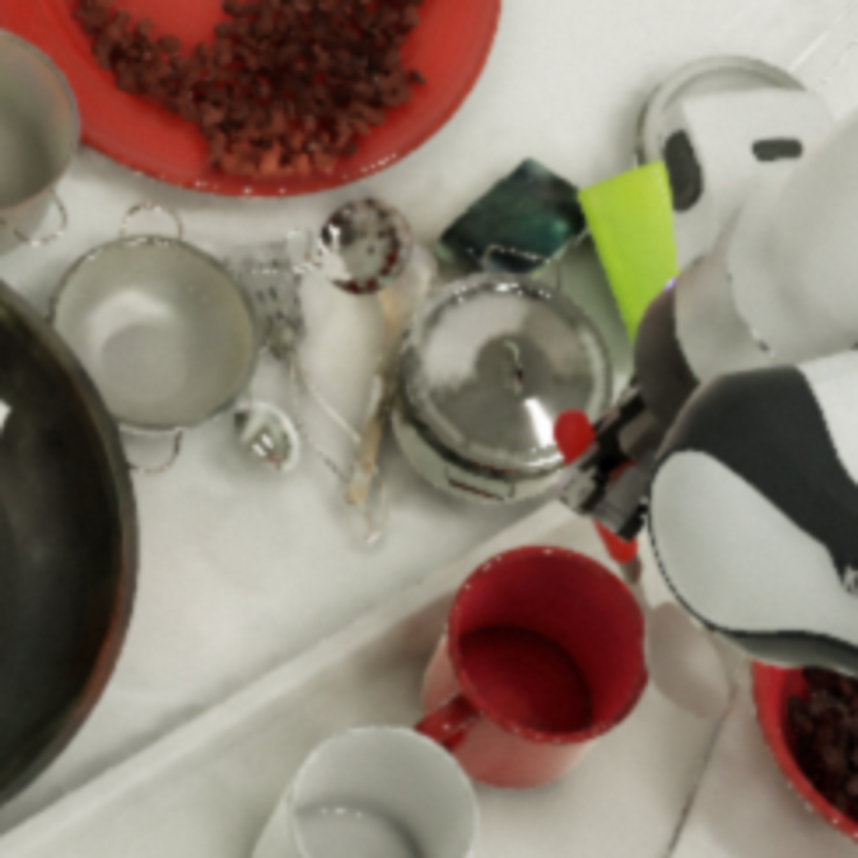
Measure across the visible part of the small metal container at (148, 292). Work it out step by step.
True size ≈ 9.6 cm
Edge pixels: (77, 260), (222, 413)
Size in the image = √((222 − 77)² + (413 − 260)²) = 211 px
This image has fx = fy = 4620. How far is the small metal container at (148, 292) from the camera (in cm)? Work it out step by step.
Distance = focal length × true size ÷ size in the image = 4620 × 9.6 ÷ 211 = 210.2 cm
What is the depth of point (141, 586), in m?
2.056
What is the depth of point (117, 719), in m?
2.029
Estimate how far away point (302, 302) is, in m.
2.126
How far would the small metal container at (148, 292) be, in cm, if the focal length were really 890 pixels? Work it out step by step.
Distance = focal length × true size ÷ size in the image = 890 × 9.6 ÷ 211 = 40.5 cm
